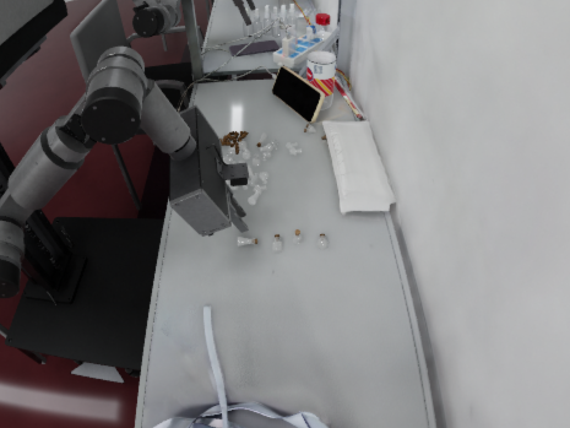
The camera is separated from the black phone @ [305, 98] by 83.6 cm.
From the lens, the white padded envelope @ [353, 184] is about 69.3 cm away.
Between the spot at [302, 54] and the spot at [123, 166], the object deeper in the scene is the spot at [123, 166].
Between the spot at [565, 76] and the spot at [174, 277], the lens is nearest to the spot at [565, 76].
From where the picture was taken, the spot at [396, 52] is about 61.7 cm away.
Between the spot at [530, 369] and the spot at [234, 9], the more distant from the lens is the spot at [234, 9].
